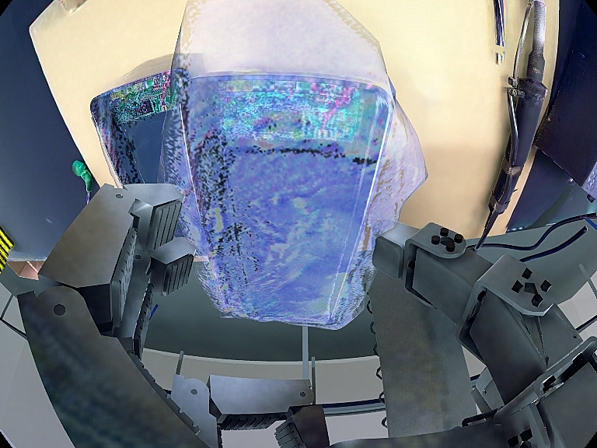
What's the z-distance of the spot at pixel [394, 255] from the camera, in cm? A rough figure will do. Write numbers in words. ten centimetres
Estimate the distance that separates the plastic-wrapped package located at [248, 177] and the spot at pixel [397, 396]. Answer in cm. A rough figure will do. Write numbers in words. forty-eight centimetres
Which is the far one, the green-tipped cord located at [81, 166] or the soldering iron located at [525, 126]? the green-tipped cord
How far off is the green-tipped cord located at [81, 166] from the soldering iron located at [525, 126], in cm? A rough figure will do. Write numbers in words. thirty-six centimetres
